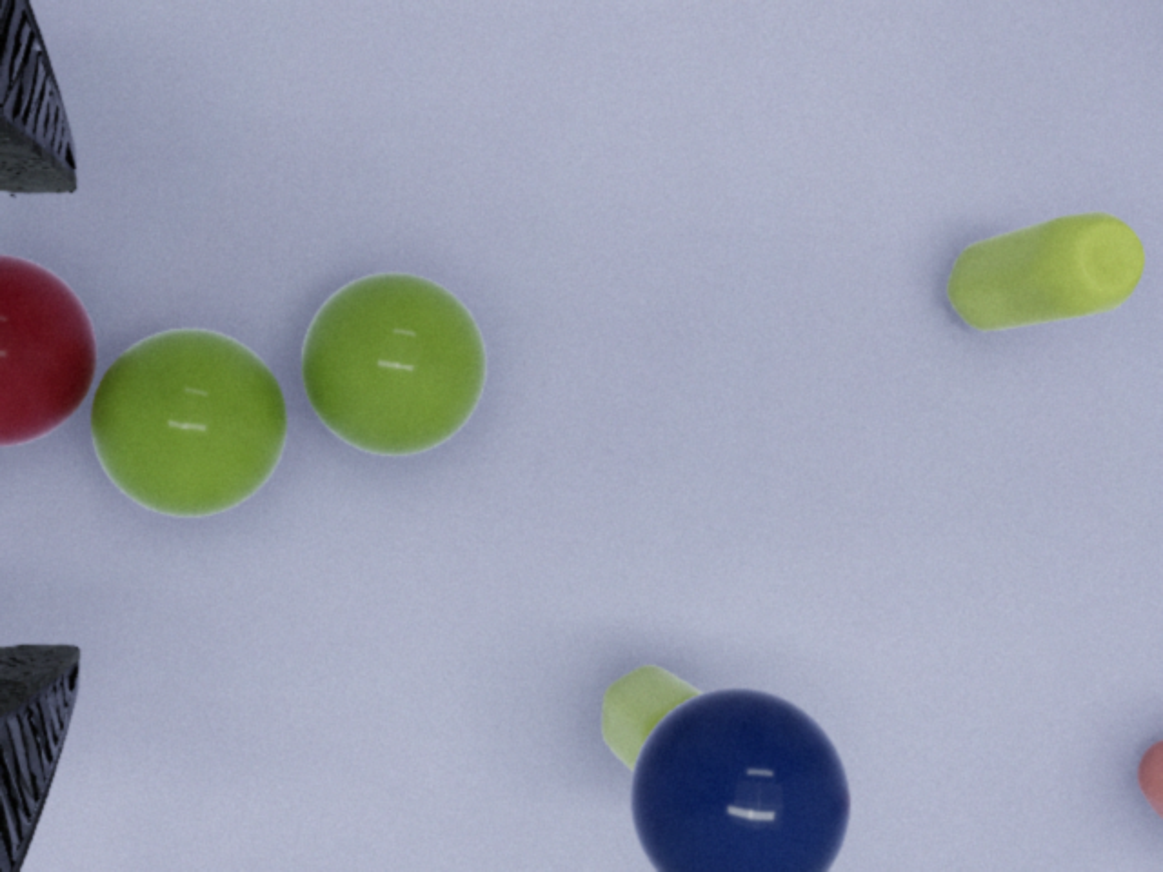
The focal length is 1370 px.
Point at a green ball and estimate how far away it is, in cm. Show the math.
Location: (159, 411)
Opposite edges: (90, 423), (286, 423)
Span in pixels = 286 - 90 = 196 px
Real span ≈ 3.4 cm
Depth = focal length × real span / span in pixels = 1370 × 3.4 / 196 = 23.8 cm
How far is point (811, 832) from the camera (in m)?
0.203
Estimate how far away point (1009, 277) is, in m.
0.267
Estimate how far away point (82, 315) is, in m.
0.245
